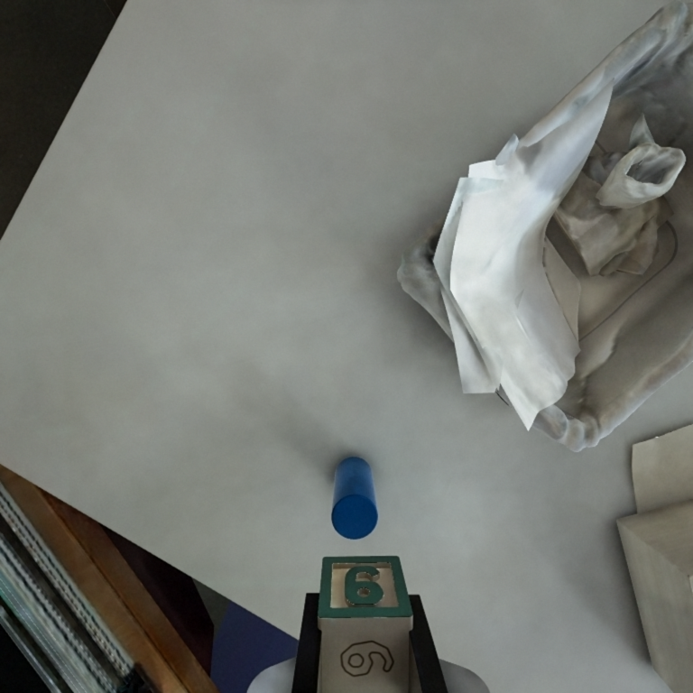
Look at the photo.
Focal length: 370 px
Say which is nearer to the lens: the spot at x=38, y=36 or the beige crumpled paper at x=648, y=237.
Options: the spot at x=38, y=36 | the beige crumpled paper at x=648, y=237
the beige crumpled paper at x=648, y=237
Say which is nearer to the lens: the blue cylinder at x=363, y=508 or the folded white napkin at x=488, y=257.
Options: the blue cylinder | the folded white napkin
the folded white napkin
Say which is nearer to the lens: the spot at x=570, y=439 or the spot at x=150, y=426.
Options: the spot at x=150, y=426 | the spot at x=570, y=439
the spot at x=570, y=439
I want to know how far the spot at x=585, y=492 is from the camera.
Options: 28.6 centimeters | 13.7 centimeters | 60.1 centimeters
28.6 centimeters
does the spot at x=188, y=245 exceed 10 centimeters in distance from the camera
Options: Yes | No
Yes
The spot at x=53, y=679 closer than 20 centimeters to the lens?
Options: No | Yes
No
At what distance from the camera does the spot at x=439, y=37 appear?
Options: 13.9 centimeters | 25.9 centimeters
25.9 centimeters
